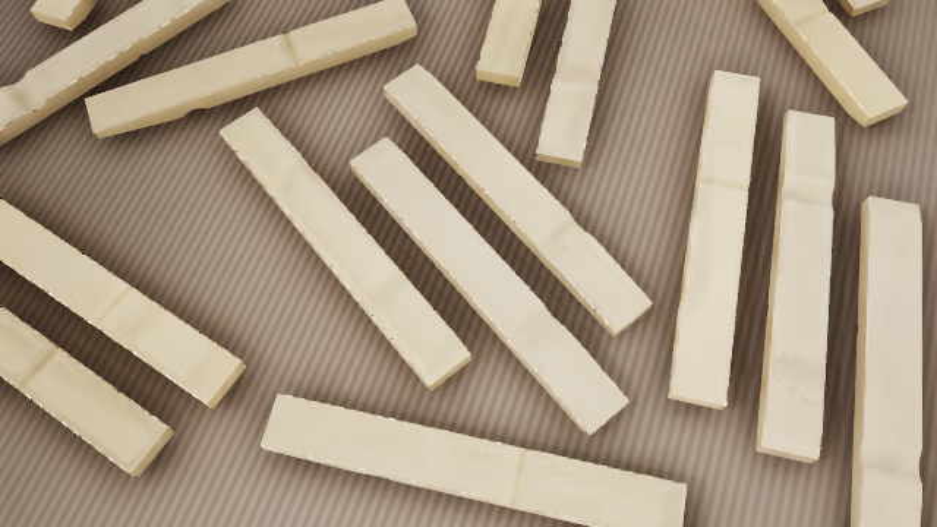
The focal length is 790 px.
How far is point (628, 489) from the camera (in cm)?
13.5
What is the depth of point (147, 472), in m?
0.143
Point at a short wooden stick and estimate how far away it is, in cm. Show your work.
Pixel: (700, 312)
Edges: (688, 236), (743, 242)
Size in the image = sqrt((743 - 688)^2 + (242 - 236)^2) = 55 px
Real size ≈ 1.1 cm
Depth = focal length * real size / size in the image = 790 * 1.1 / 55 = 15.8 cm
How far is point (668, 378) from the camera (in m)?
0.148
